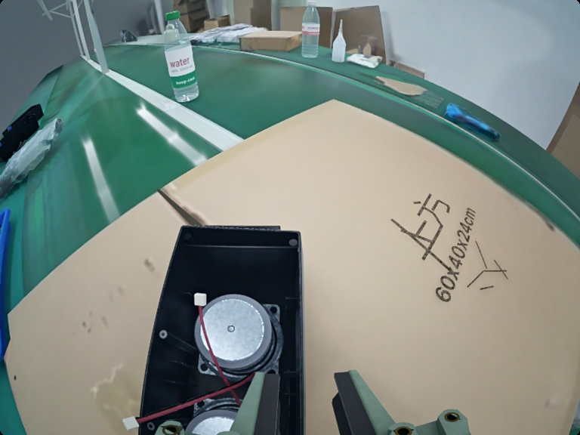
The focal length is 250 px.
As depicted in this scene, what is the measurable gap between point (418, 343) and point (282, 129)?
0.37 metres

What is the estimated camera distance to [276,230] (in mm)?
177

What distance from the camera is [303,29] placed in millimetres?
694

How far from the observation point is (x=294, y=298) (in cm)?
15.9

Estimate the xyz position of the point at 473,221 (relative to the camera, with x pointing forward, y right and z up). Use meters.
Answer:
(0.267, 0.242, -0.005)

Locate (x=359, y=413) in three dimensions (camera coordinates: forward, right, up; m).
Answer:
(0.073, 0.027, -0.076)

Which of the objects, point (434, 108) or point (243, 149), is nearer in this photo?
point (243, 149)

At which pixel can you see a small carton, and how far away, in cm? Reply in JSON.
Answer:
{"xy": [279, 40], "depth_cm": 81.7}

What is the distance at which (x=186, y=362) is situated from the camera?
0.508 feet

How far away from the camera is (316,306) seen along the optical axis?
0.21 meters

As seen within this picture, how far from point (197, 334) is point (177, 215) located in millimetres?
173

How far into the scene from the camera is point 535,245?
0.761 feet

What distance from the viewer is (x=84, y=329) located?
178 mm

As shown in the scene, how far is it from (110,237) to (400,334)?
34.1 centimetres

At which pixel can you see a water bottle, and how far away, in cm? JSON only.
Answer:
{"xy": [311, 30], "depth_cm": 68.8}

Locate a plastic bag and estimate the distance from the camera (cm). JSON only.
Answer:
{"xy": [27, 154], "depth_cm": 34.5}

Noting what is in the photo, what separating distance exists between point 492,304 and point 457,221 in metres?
0.12

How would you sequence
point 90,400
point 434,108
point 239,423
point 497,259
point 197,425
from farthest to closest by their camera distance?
point 434,108 → point 497,259 → point 90,400 → point 197,425 → point 239,423

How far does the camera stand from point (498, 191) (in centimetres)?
30.6

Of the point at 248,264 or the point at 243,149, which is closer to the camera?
the point at 248,264
